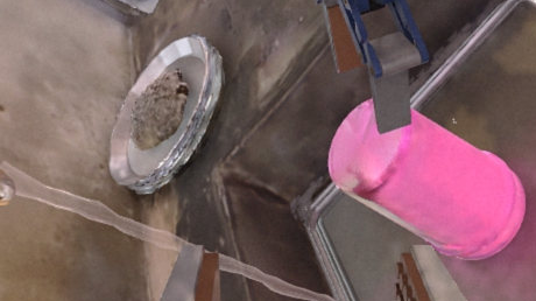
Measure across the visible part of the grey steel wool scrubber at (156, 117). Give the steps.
Real span ≈ 9.5 cm
Edges: (151, 148), (165, 73)
Span in pixels = √((165 − 151)² + (148 − 73)²) = 76 px
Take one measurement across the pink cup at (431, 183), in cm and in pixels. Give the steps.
Real span ≈ 16.1 cm
Edges: (336, 130), (517, 231)
Span in pixels = √((517 − 336)² + (231 − 130)²) = 207 px
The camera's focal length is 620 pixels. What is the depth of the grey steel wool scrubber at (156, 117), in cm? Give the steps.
Distance from the camera = focal length × real span ÷ span in pixels = 620 × 9.5 ÷ 76 = 77.5 cm
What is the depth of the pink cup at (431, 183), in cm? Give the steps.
Distance from the camera = focal length × real span ÷ span in pixels = 620 × 16.1 ÷ 207 = 48.2 cm
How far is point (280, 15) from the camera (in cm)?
72.1
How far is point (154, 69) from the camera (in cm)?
85.3
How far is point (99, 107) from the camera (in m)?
0.91
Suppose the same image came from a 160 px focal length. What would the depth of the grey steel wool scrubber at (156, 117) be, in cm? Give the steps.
Distance from the camera = focal length × real span ÷ span in pixels = 160 × 9.5 ÷ 76 = 20.0 cm
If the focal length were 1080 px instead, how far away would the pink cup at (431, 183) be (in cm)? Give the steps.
Distance from the camera = focal length × real span ÷ span in pixels = 1080 × 16.1 ÷ 207 = 84.0 cm
